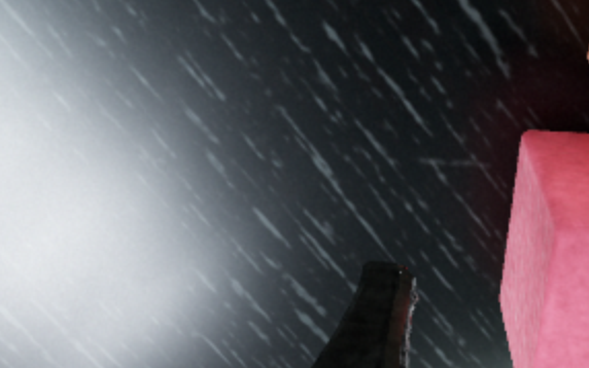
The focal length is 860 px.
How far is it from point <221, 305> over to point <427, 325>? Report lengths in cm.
Roughly 4.0 cm.
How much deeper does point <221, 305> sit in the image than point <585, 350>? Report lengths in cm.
Estimated 4.5 cm.
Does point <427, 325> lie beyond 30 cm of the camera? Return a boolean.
False
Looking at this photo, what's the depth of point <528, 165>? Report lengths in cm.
Somewhere near 13.9 cm.
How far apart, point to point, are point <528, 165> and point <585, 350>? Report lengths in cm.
My estimate is 3.1 cm.
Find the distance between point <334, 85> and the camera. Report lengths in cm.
14.6 cm from the camera.
